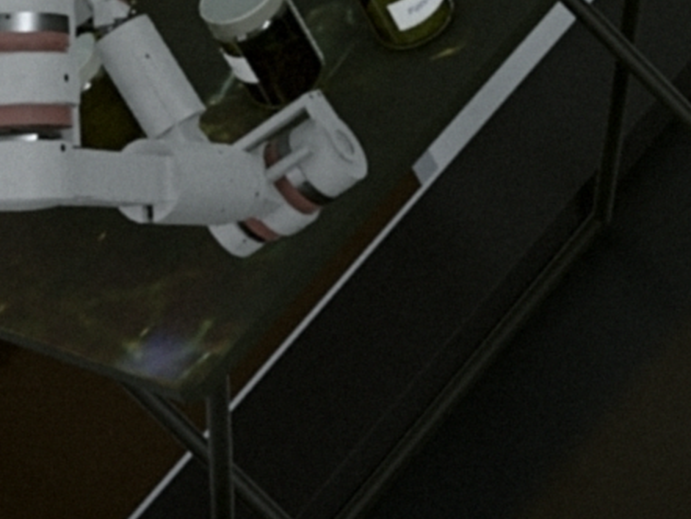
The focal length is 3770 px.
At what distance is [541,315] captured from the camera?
168.46 inches

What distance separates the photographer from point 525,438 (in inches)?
163.14

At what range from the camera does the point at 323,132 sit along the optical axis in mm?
3102

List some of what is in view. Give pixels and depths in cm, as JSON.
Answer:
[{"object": "clear fennel jar", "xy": [394, 11], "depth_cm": 341.6}]

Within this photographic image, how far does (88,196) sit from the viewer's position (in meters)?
2.838

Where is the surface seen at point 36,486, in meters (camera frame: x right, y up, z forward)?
(-0.339, -0.250, 4.144)

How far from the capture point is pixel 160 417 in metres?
3.689

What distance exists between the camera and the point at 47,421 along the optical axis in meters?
4.134

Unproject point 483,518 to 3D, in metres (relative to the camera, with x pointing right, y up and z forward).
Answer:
(0.149, -0.279, 4.081)

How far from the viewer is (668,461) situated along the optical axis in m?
4.024

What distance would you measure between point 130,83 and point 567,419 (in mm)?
1119

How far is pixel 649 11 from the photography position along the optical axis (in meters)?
4.530
